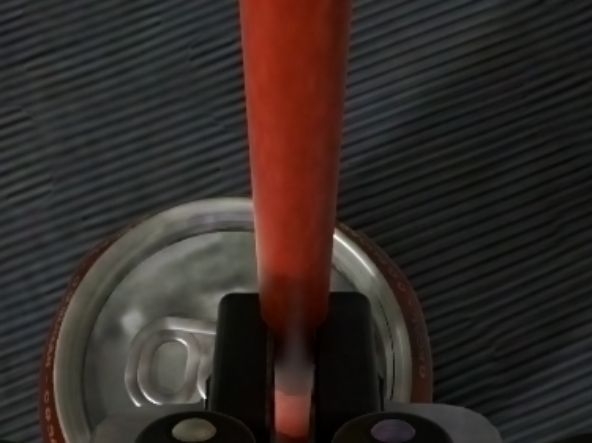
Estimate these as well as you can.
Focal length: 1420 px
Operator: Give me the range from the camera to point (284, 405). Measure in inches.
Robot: 7.9 inches
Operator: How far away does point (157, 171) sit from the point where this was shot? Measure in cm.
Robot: 35.2 centimetres
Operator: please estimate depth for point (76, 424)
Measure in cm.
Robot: 21.5 centimetres
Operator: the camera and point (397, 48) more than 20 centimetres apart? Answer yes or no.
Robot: Yes
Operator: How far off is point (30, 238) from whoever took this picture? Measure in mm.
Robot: 347 millimetres
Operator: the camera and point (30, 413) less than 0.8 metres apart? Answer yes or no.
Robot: Yes
